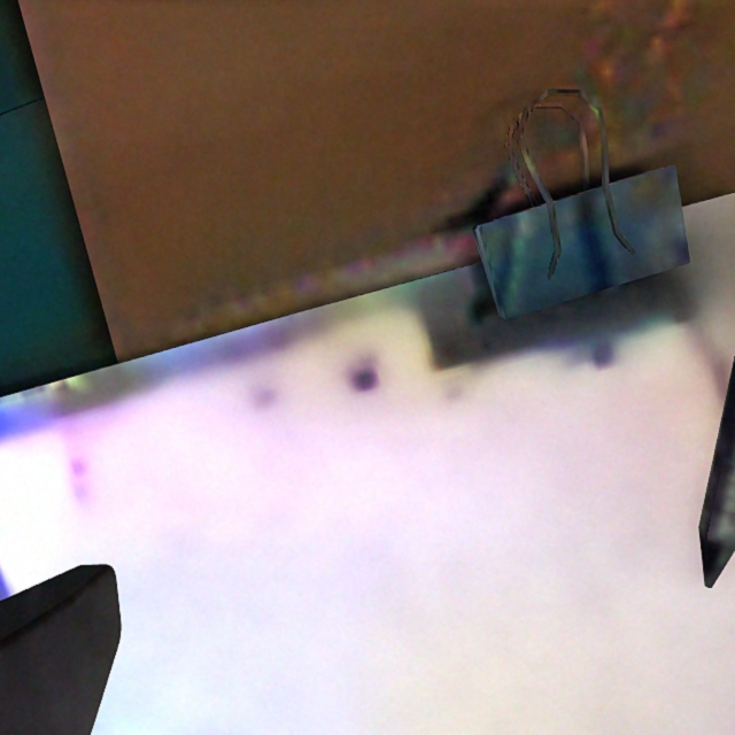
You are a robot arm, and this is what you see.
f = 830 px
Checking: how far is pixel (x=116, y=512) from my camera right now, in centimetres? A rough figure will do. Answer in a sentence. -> Pixel (x=116, y=512) has a depth from the camera of 18cm.
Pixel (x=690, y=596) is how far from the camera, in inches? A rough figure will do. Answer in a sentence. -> Measured from the camera, pixel (x=690, y=596) is 7in away.
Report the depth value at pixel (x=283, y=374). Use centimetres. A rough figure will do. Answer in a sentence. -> In camera coordinates, pixel (x=283, y=374) has a depth of 17cm.
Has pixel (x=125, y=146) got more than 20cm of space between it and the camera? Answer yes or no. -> No.
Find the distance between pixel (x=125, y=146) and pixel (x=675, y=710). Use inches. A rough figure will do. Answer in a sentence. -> The vector from pixel (x=125, y=146) to pixel (x=675, y=710) has a length of 7in.
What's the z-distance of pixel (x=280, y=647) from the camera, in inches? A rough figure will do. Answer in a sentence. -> Pixel (x=280, y=647) appears at a camera distance of 7in.
